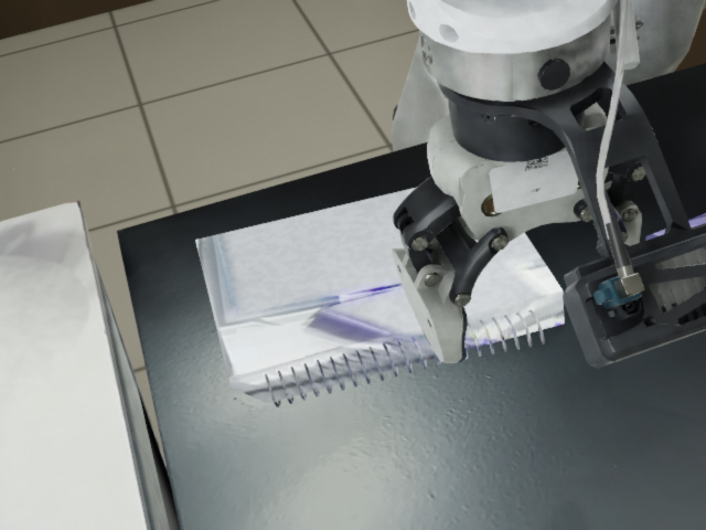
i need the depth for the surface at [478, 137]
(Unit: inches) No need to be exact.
19 inches.
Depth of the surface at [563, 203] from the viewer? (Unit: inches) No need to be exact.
20 inches.
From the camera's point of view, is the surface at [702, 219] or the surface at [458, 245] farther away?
The surface at [702, 219].
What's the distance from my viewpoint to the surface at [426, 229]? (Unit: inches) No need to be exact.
20 inches.
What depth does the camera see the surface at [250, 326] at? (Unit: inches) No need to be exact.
28 inches.
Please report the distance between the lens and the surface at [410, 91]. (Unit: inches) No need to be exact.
50 inches.
